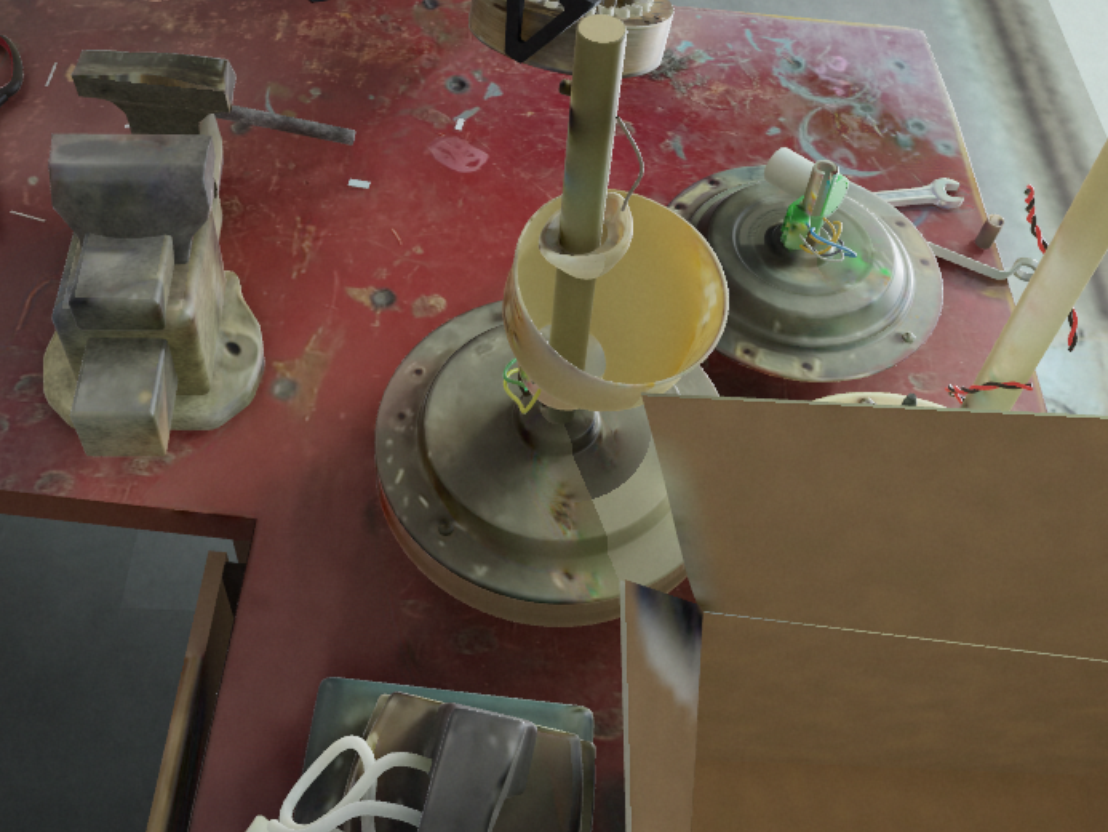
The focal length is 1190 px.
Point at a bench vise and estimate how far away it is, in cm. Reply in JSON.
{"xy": [138, 216], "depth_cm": 73.3}
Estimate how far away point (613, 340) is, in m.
0.665
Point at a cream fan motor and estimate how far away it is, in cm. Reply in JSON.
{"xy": [1000, 375], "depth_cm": 57.2}
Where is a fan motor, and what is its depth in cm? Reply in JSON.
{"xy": [592, 290], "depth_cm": 61.4}
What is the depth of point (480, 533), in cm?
67.9
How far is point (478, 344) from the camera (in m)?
0.751
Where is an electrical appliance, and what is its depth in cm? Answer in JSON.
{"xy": [477, 781], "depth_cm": 49.1}
